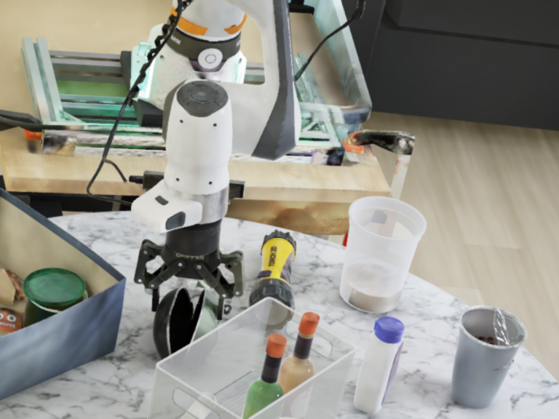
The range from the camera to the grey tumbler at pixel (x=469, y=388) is 328 cm.
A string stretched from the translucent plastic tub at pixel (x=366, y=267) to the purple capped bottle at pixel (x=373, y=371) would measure 25 cm.
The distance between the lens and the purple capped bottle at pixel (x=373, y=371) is 321 cm.
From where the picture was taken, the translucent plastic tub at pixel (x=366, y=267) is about 342 cm away.
